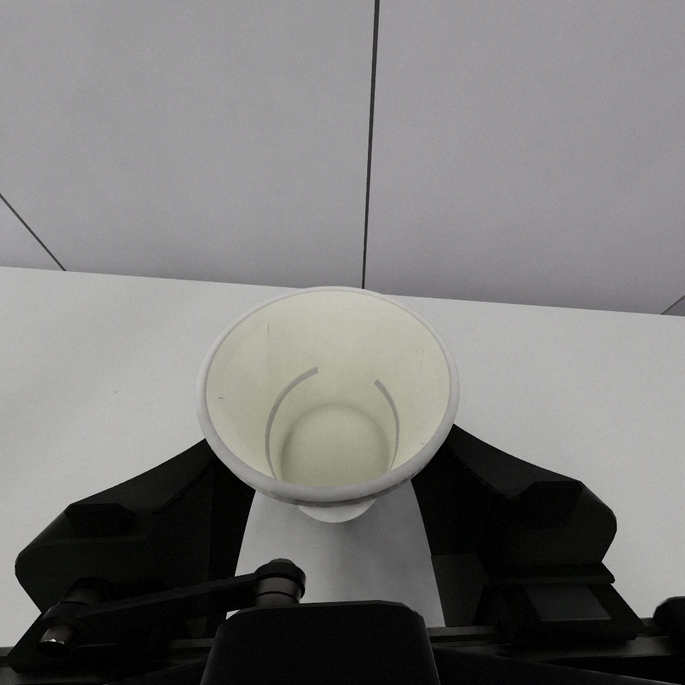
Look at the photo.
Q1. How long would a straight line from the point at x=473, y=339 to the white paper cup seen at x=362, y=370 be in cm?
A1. ~16.4 cm

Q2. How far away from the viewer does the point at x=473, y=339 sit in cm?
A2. ~23.7 cm

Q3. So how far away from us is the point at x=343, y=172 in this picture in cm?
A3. ~25.3 cm

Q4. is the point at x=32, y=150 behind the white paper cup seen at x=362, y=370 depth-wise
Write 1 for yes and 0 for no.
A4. 1

